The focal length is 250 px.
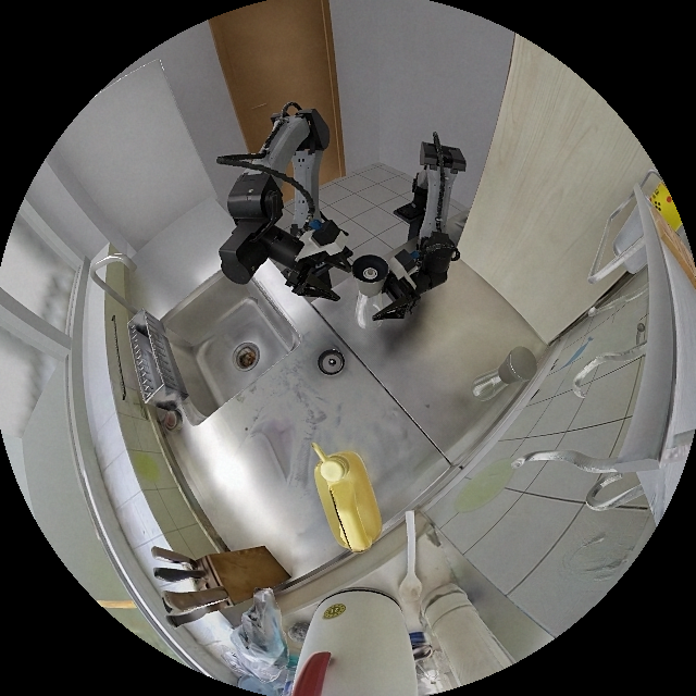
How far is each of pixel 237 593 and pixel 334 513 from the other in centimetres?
23.9

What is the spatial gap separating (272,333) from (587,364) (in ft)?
2.761

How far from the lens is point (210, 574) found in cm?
23.3

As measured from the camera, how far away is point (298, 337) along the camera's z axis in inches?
24.85

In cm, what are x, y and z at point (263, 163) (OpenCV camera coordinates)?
(-13.8, -30.3, 30.8)

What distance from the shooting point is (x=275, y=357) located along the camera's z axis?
798 millimetres

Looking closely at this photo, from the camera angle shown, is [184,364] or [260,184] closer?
[260,184]

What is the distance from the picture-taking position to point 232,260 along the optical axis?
0.327 metres

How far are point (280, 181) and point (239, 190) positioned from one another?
0.072 m

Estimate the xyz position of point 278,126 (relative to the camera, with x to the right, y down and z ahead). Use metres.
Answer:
(-0.124, -0.398, 0.304)

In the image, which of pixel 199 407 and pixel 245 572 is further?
pixel 199 407

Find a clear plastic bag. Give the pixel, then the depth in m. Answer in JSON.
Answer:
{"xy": [268, 614], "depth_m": 0.210}

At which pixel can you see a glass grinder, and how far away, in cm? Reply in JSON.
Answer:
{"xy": [365, 306], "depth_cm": 45.9}

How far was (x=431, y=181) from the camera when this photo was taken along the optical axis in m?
0.419

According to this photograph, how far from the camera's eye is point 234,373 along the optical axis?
2.578ft

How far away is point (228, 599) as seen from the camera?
0.670ft

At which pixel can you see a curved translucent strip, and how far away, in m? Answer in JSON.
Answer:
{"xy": [616, 357], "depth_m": 0.074}

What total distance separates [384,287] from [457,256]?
173 millimetres

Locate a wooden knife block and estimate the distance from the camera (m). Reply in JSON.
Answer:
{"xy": [223, 570], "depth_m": 0.252}

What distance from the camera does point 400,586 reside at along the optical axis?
246 millimetres

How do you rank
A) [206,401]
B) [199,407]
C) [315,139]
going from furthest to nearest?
[206,401]
[199,407]
[315,139]
